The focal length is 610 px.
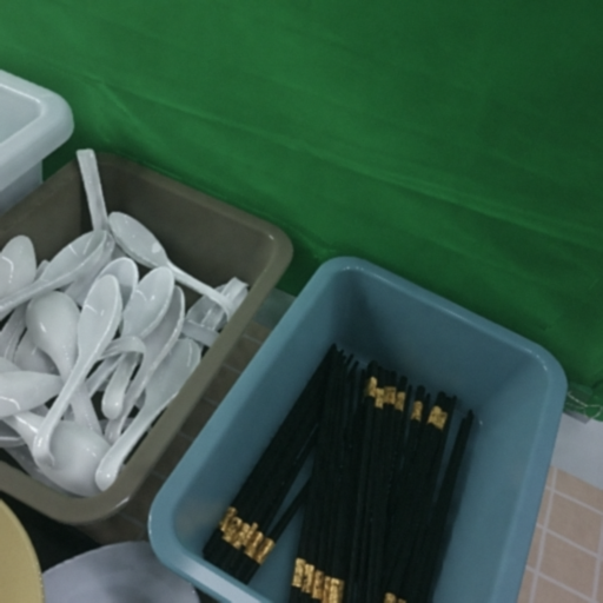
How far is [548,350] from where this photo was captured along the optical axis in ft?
1.738

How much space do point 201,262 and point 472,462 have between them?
309mm

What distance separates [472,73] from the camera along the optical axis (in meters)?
0.396

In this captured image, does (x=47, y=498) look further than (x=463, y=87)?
No

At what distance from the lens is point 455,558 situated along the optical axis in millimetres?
450

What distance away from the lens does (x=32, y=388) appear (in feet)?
1.435

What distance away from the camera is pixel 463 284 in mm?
519

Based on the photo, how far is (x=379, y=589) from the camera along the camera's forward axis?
0.441 meters

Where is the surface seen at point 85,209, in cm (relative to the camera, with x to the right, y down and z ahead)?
(-20.4, -8.7, 57.5)

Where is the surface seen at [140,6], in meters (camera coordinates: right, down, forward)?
(-0.123, -0.226, 0.465)

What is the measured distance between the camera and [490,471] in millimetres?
488

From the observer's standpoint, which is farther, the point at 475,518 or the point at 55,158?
the point at 55,158

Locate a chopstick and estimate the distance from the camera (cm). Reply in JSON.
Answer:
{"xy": [408, 572], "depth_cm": 45.5}

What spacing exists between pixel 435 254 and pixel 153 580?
32.6 cm

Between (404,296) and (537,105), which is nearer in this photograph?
(537,105)

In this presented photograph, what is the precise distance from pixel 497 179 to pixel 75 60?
1.215ft

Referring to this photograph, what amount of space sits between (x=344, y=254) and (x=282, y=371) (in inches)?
5.25

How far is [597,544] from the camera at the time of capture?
507 mm
